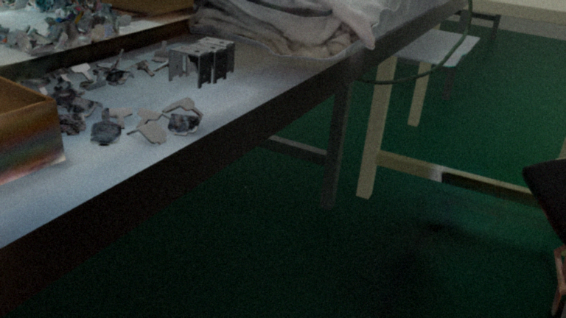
Distance of pixel (250,31) from the lens?
A. 669 millimetres B. 142 millimetres C. 238 millimetres D. 399 millimetres
A. 669 millimetres

what is the distance from camera to pixel (177,26) minus the distance to pixel (51,23)
A. 146 millimetres B. 76 millimetres C. 281 millimetres
A. 146 millimetres

Which of pixel (165,53) and pixel (49,63) is at the front, depth-wise?
A. pixel (49,63) B. pixel (165,53)
A. pixel (49,63)

